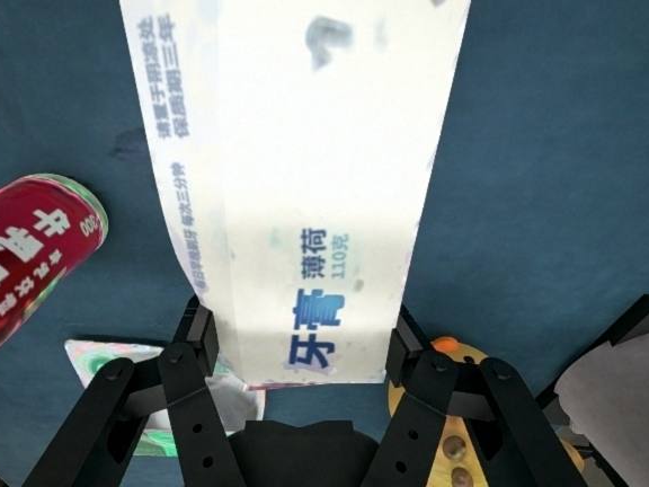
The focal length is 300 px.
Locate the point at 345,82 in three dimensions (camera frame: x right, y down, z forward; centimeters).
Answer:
(0.5, -4.2, 8.0)

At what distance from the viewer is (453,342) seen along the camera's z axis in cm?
23.6

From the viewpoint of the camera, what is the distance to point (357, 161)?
3.53 inches

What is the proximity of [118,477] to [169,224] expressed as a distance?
0.080 m

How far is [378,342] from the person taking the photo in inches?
4.84

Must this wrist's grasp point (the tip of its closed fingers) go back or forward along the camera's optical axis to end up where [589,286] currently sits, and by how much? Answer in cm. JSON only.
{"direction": "forward", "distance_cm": 11.0}

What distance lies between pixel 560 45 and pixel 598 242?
0.141 meters

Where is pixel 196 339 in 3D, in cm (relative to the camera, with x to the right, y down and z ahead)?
(-4.8, 3.5, 10.7)

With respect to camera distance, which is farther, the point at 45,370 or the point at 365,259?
the point at 45,370

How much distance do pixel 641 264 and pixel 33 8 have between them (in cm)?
40.3

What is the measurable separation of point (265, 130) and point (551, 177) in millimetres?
195

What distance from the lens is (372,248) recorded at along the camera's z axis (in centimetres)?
10.3

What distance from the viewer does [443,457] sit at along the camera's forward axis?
8.26 inches

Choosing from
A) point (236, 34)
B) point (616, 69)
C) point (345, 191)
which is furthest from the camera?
point (616, 69)

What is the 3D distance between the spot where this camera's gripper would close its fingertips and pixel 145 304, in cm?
15.1

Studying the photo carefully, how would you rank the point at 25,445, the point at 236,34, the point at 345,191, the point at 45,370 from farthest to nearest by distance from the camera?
the point at 25,445, the point at 45,370, the point at 345,191, the point at 236,34

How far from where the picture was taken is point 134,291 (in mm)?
218

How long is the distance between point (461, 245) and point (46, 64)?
0.264m

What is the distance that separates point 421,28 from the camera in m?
0.078

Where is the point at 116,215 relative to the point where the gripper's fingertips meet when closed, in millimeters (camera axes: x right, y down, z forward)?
(-121, -43, 36)

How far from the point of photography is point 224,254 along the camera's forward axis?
100mm

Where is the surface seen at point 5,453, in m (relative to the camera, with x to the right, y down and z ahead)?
(-0.393, 0.258, 0.331)

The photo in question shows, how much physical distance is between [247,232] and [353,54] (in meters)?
0.058

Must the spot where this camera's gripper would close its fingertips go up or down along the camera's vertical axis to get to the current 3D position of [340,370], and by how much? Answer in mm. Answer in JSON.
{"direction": "down", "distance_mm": 29}

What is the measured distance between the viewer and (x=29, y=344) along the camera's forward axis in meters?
0.237

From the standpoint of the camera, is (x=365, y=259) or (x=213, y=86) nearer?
(x=213, y=86)

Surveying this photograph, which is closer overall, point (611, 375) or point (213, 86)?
point (213, 86)
